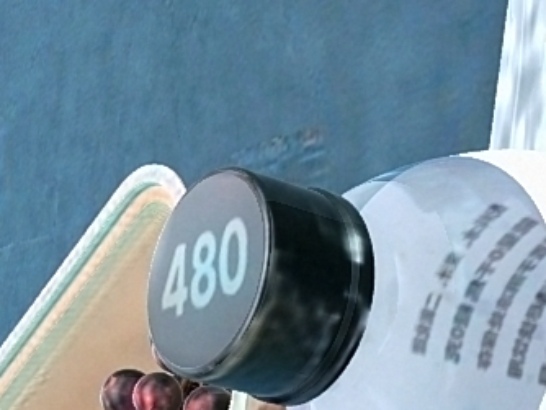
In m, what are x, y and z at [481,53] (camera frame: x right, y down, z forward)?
(0.071, -0.051, 0.486)

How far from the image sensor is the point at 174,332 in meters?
0.201

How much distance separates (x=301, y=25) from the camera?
1.891 ft

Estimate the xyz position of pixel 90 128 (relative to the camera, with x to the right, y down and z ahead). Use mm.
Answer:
(-88, -37, 700)

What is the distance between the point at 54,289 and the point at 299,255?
37.3 cm

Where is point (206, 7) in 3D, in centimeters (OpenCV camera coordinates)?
(-2.9, -8.8, 63.9)

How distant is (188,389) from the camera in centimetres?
54.2

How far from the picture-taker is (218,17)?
24.79 inches

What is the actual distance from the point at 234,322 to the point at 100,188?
19.41 inches

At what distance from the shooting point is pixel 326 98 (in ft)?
1.808

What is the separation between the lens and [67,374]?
575mm

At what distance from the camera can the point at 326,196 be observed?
0.671ft

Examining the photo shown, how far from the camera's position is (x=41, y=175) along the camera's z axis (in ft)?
2.394

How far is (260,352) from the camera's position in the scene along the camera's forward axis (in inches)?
7.52
